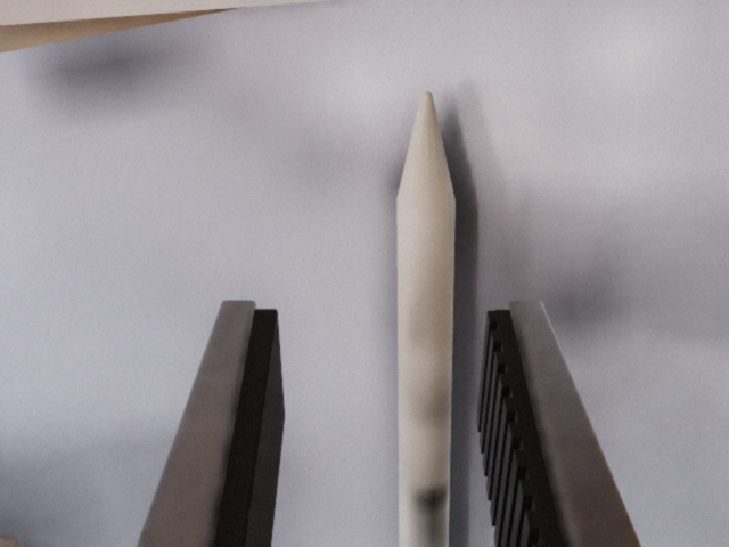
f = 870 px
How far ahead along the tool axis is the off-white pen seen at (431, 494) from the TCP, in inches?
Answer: 0.4in
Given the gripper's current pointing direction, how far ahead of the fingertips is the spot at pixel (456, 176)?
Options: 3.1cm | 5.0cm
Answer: 3.1cm
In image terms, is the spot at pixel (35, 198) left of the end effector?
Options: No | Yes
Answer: Yes
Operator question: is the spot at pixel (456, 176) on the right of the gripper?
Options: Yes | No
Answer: Yes
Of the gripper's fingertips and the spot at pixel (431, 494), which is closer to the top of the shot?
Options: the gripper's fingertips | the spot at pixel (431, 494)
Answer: the gripper's fingertips
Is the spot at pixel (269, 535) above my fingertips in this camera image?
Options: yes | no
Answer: no
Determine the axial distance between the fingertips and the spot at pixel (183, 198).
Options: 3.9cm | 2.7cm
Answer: 3.9cm
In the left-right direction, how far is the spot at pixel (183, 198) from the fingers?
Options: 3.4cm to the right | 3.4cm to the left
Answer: 3.4cm to the left
